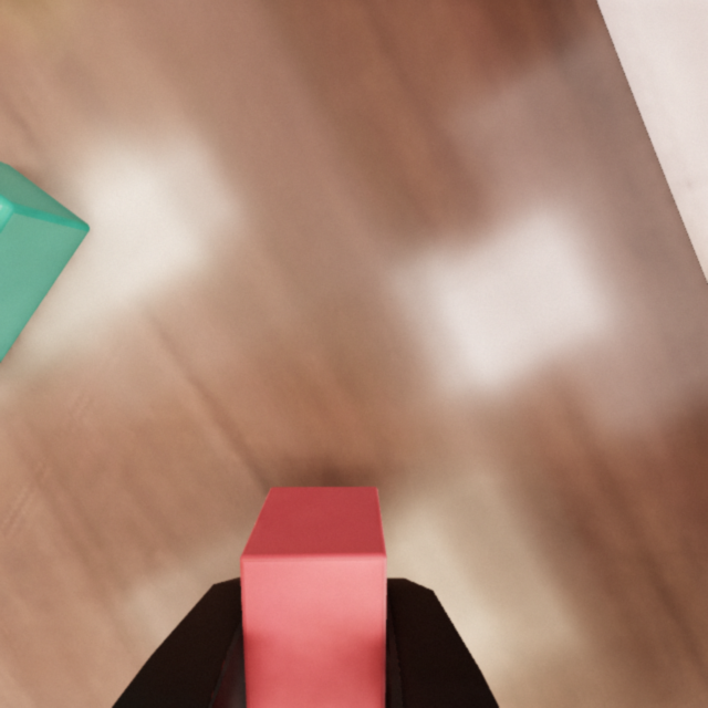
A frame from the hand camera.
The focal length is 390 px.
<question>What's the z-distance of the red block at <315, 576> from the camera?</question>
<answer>7.6 centimetres.</answer>
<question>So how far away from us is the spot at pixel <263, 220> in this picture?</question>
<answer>11.7 centimetres.</answer>
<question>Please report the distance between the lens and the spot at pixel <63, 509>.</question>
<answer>12.9 centimetres.</answer>
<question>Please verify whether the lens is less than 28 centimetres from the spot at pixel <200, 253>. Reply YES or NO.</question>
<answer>YES.</answer>
